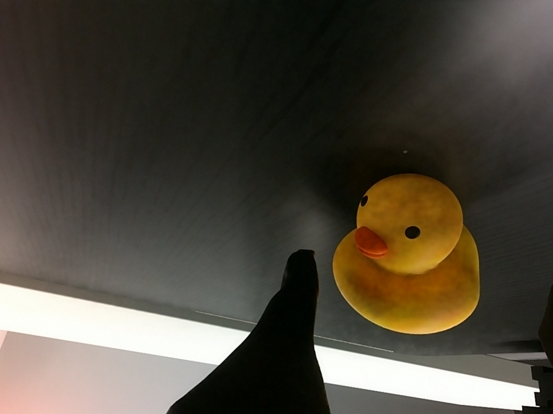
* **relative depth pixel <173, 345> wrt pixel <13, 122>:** 56 cm
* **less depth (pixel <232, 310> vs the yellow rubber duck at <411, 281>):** the yellow rubber duck at <411, 281>
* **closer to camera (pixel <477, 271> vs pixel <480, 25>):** pixel <480, 25>
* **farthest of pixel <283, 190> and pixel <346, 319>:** pixel <346, 319>
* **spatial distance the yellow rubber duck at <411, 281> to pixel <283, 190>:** 5 cm
